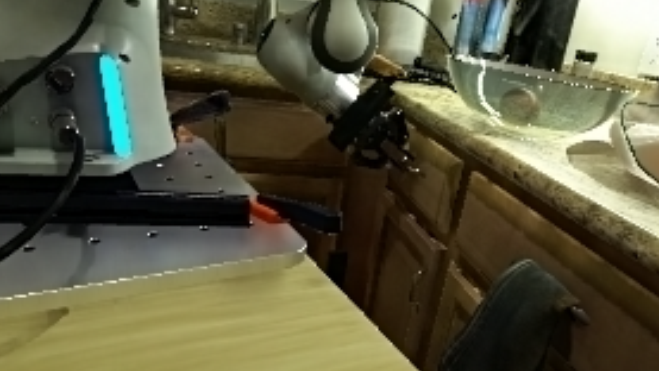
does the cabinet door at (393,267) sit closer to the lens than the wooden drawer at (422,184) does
no
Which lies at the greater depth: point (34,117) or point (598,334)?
point (598,334)
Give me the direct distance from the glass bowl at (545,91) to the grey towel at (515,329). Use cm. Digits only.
31.3
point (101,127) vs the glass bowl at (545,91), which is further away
glass bowl at (545,91)
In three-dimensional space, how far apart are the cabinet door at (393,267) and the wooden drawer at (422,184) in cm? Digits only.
24.9
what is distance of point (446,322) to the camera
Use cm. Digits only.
79.4
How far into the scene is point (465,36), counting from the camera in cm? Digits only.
152.4
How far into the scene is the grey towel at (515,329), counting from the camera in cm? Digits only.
50.9
